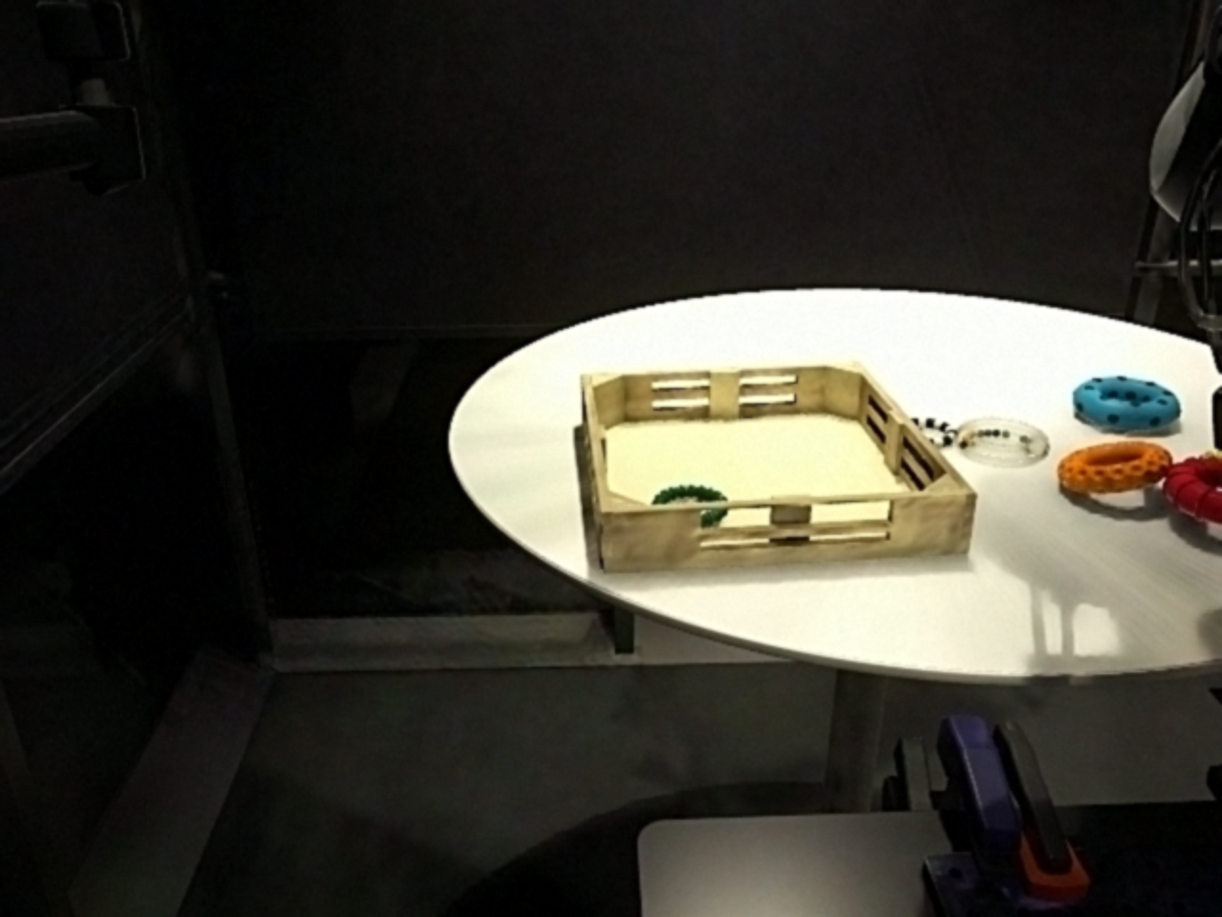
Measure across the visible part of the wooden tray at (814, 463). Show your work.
Real size ≈ 28.7 cm
Opposite edges: (588, 474), (941, 454)
Apparent size = √((941 − 588)² + (474 − 454)²) = 354 px
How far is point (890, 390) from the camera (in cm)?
110.5
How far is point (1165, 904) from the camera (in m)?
0.50
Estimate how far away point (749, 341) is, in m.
1.27
